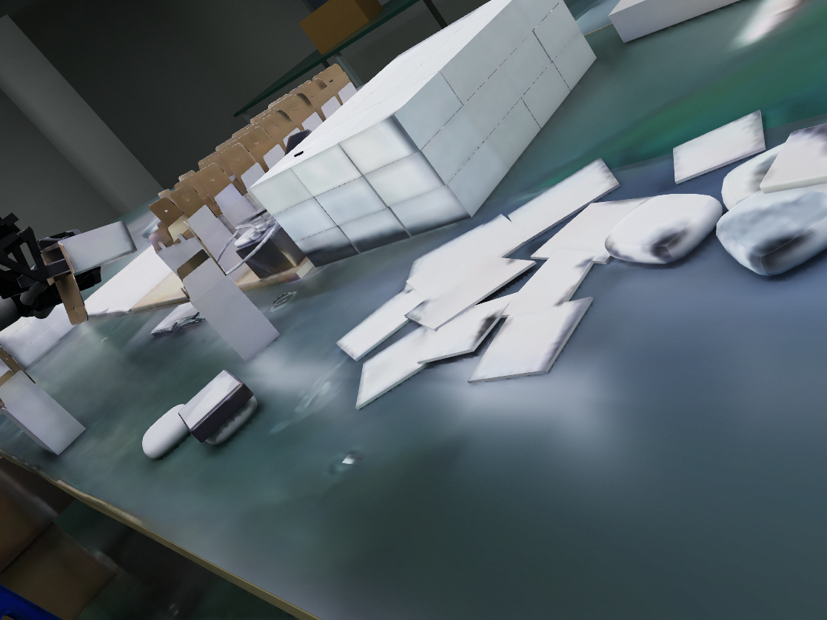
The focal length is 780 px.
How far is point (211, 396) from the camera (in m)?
0.836
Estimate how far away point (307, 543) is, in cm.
56.3
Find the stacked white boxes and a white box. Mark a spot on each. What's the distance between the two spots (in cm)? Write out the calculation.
Stacked white boxes: at (523, 61), depth ≈ 103.8 cm
White box: at (337, 168), depth ≈ 97.3 cm
Offset across the image ≈ 28.0 cm
Depth offset = 103.8 − 97.3 = 6.5 cm
Total distance = √(offset across the image² + depth offset²) = √(28.0² + 6.5²) = 28.7 cm
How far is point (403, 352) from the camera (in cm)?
72.0
